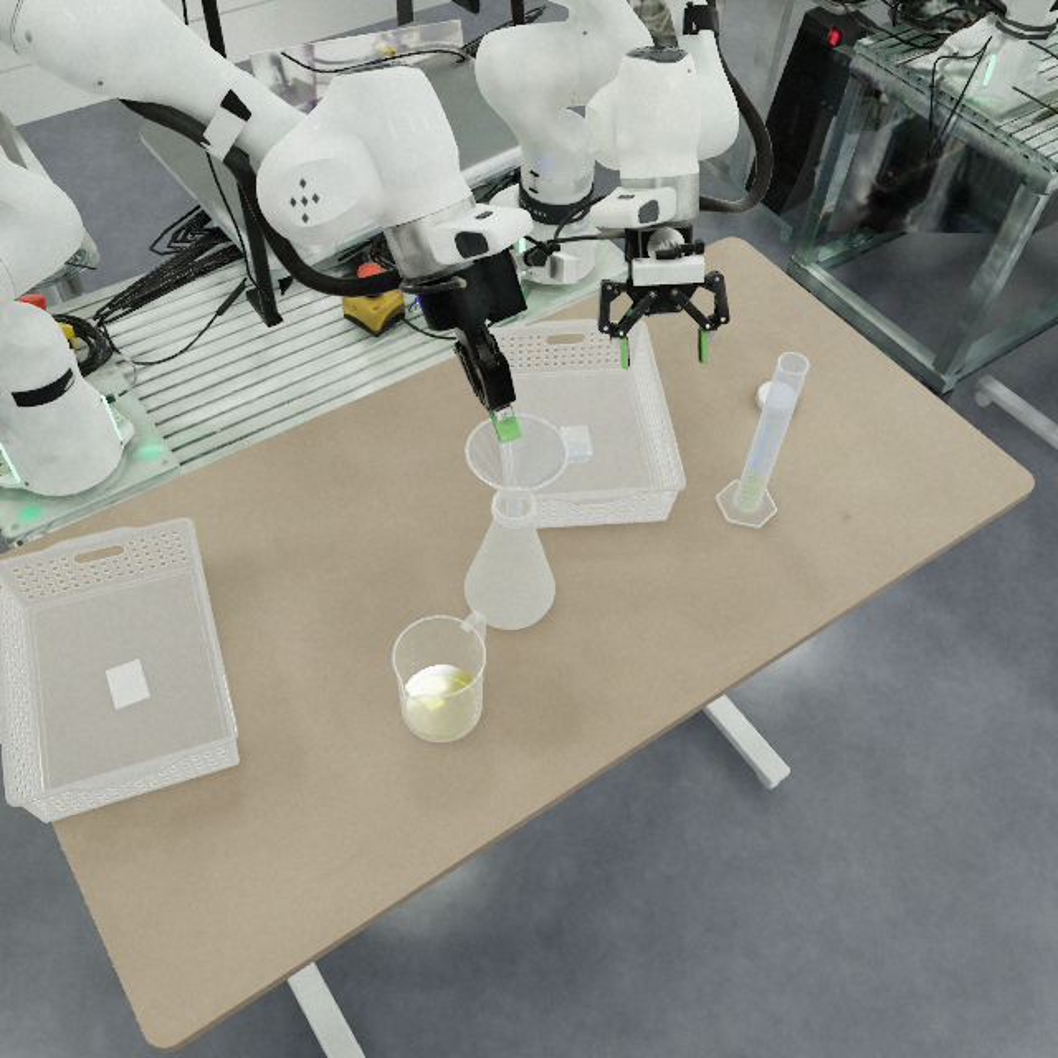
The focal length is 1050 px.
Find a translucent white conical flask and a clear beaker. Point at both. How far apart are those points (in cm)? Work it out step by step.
Translucent white conical flask: pixel (500, 592), depth ≈ 113.6 cm
Clear beaker: pixel (445, 650), depth ≈ 110.3 cm
Gap in the image plane ≈ 8.2 cm
Depth gap = 113.6 − 110.3 = 3.3 cm
Distance = √(gap in the image plane² + depth gap²) = √(8.2² + 3.3²) = 8.8 cm
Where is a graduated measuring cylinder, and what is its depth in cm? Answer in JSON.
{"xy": [781, 400], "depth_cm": 113.4}
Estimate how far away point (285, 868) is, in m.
1.009
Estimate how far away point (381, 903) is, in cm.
99.3
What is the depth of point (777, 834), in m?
1.981
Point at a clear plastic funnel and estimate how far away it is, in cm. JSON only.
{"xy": [539, 453], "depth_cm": 104.3}
